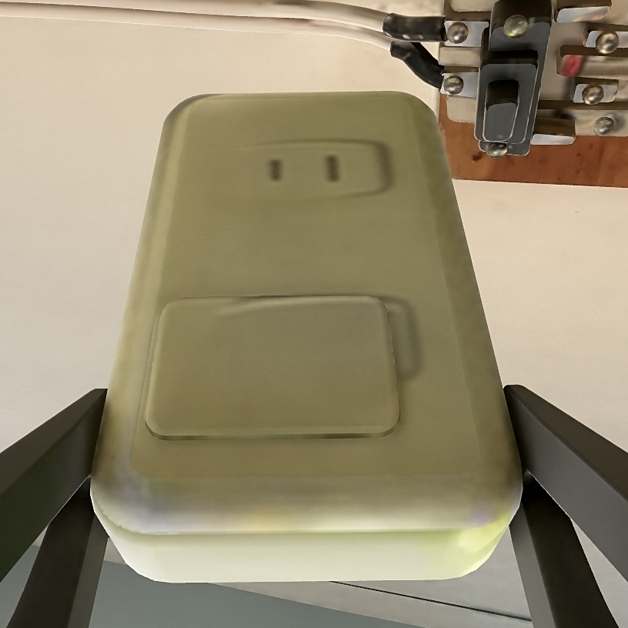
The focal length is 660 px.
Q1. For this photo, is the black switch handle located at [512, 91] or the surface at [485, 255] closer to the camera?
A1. It's the black switch handle located at [512, 91].

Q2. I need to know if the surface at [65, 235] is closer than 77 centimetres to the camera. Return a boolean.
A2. true

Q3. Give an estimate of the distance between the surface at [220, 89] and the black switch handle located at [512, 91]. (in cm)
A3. Roughly 13.2 centimetres.

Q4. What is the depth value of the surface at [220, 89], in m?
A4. I'd say 0.265 metres.

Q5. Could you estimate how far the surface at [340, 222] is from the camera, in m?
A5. That's 0.128 metres.

